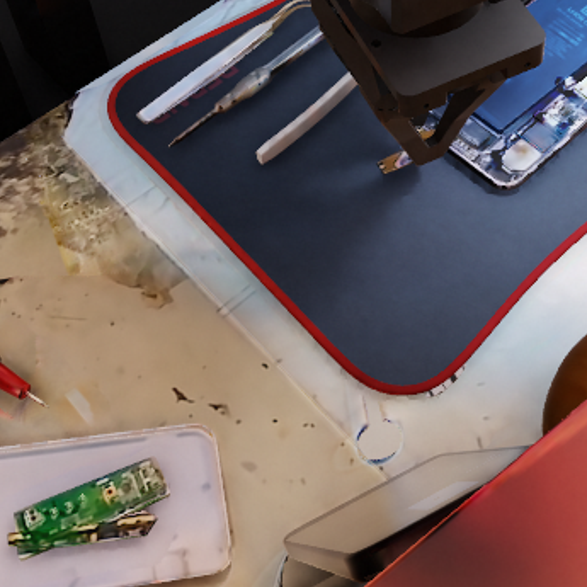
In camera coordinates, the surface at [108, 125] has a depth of 648 mm.
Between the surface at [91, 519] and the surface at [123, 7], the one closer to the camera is the surface at [91, 519].
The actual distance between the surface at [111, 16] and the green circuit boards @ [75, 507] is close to 882 mm.
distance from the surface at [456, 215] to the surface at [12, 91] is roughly 717 mm
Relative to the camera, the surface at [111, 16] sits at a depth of 1319 mm.
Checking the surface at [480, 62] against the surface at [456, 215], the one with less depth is the surface at [480, 62].
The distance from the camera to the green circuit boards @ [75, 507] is 527 mm.
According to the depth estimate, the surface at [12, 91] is 1212 mm from the camera.
